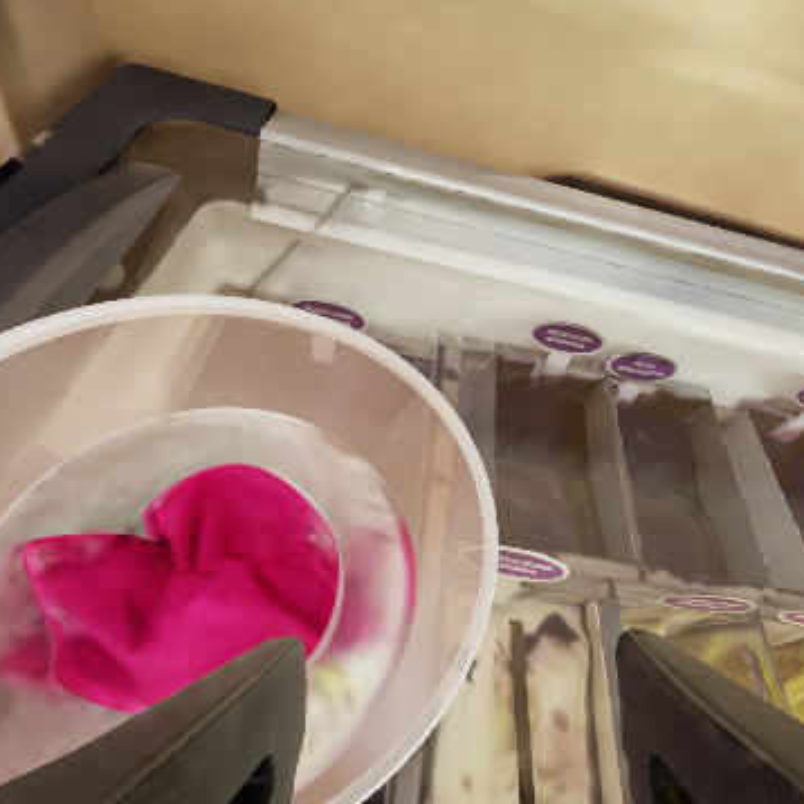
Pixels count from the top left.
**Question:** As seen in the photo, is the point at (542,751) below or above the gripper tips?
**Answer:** Below

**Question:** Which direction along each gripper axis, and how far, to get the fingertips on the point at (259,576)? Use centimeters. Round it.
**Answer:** Left by 7 cm; down by 5 cm; forward by 11 cm

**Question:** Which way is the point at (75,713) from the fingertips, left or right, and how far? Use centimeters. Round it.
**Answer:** Left by 12 cm

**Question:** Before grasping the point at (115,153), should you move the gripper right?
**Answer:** No

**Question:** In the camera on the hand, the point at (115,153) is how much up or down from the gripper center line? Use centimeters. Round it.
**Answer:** Up by 14 cm

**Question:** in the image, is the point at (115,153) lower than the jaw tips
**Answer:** No

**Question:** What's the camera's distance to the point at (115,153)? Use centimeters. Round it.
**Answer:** About 38 cm

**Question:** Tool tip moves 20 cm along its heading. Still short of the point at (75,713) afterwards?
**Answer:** No

